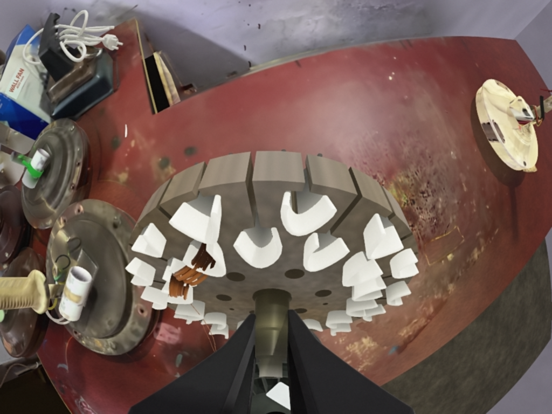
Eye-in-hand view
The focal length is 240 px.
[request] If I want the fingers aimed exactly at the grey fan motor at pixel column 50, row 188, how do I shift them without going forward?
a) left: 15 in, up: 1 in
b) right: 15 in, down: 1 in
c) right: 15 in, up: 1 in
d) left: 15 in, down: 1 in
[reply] a
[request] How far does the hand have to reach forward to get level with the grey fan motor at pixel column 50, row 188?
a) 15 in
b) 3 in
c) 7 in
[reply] c
